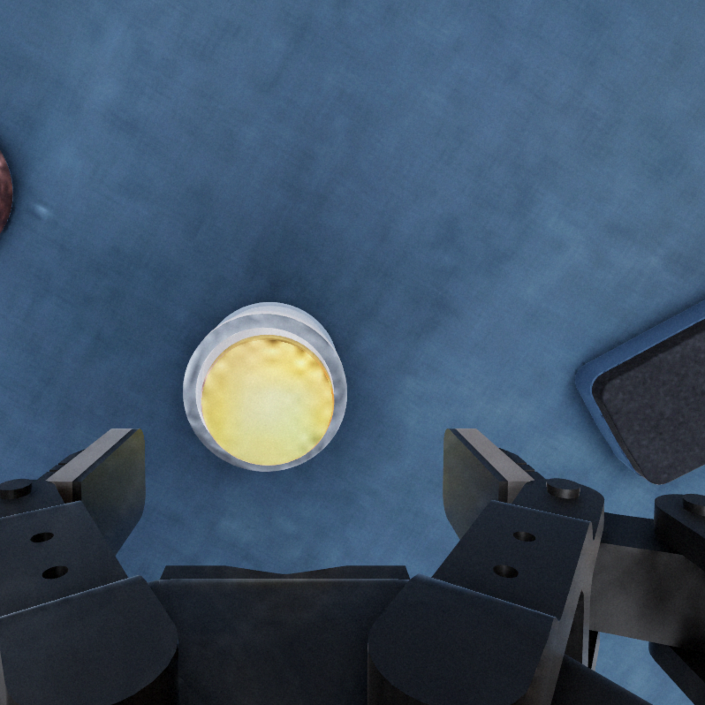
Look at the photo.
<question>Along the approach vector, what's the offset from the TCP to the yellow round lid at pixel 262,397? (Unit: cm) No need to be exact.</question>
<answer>6cm or so.</answer>
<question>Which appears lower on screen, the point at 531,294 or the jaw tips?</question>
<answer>In the image, the jaw tips appear lower than the point at 531,294.</answer>
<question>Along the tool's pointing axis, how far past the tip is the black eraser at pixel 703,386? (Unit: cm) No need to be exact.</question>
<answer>8cm.</answer>
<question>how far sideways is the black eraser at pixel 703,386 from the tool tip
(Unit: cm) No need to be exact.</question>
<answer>My estimate is 16cm right.</answer>
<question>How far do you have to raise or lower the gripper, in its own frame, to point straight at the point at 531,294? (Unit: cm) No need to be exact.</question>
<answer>Move 4cm up.</answer>
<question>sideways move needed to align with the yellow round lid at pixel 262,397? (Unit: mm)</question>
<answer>From here, 12mm left.</answer>
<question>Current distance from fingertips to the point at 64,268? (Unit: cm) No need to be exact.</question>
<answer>About 15cm from the point at 64,268.</answer>
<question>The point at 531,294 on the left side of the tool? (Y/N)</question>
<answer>N</answer>
